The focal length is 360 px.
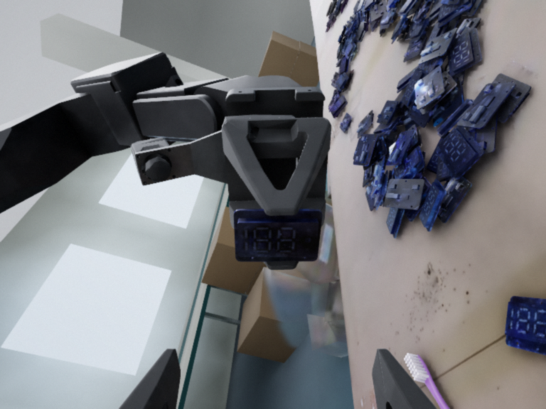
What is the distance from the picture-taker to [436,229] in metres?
0.35

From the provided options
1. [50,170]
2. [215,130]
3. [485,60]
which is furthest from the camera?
[50,170]

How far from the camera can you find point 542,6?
30.5 centimetres

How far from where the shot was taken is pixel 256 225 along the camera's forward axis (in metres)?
0.17

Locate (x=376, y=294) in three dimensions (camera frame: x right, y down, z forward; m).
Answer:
(0.121, 0.105, 0.417)

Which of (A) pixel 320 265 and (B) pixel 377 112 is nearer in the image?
(B) pixel 377 112

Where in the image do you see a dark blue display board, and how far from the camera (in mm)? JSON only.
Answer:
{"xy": [258, 234], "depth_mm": 177}

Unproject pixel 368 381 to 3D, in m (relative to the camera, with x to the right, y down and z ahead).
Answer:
(0.102, 0.189, 0.380)

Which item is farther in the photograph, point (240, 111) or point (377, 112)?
point (377, 112)

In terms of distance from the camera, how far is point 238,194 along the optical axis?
0.25m

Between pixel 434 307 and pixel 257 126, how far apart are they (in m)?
0.23

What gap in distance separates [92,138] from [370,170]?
0.41m

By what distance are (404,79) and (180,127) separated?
30.5 centimetres

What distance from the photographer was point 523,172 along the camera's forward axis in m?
0.27

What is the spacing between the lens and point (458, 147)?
0.32 meters

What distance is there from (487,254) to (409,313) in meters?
0.10

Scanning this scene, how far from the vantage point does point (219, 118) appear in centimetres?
33.1

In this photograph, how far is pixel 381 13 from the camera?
0.69 m
